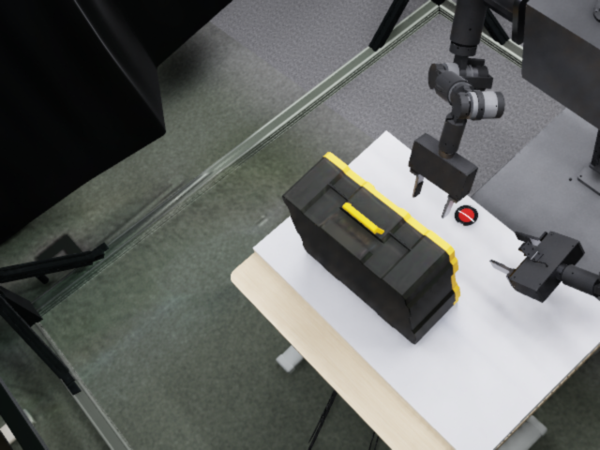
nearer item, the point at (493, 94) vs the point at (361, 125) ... the point at (493, 94)
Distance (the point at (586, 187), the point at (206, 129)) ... 4.8 ft
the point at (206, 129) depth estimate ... 10.8 ft
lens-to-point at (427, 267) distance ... 5.9 ft
